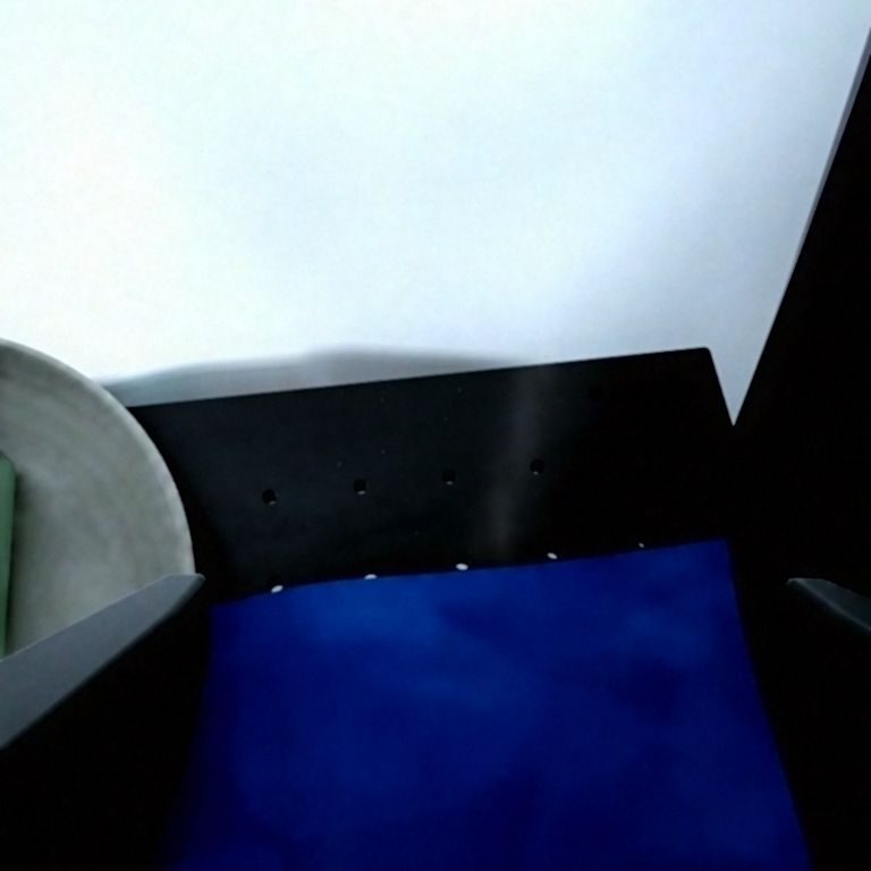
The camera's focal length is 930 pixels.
Prompt: Alignment to point (700, 811), two components please: lateral and vertical. Measure in inches. Reply in plain English.
Response: 2.8in right and 5.2in down, roughly.

Prompt: Would you need to slide right to line up with point (301, 719)?
Response: No.

Prompt: For alignment with point (235, 574), would you move the gripper left or right? Reply in plain English.
Response: I'm going with left.

Prompt: How much farther forward along the gripper's axis is point (235, 574) than the fingertips? Measure in inches. Reply in plain English.
Response: I'd say 6.7in.

Prompt: How far does the TCP still need to travel forward to reach the level of point (301, 719)? Measure in inches. Reply in plain English.
Response: Estimated 5.4in.

Prompt: How far forward, along the gripper's axis, is point (700, 811) from the tips of the jaws? Measure in inches. Reply in plain English.
Response: That'd be 4.8in.

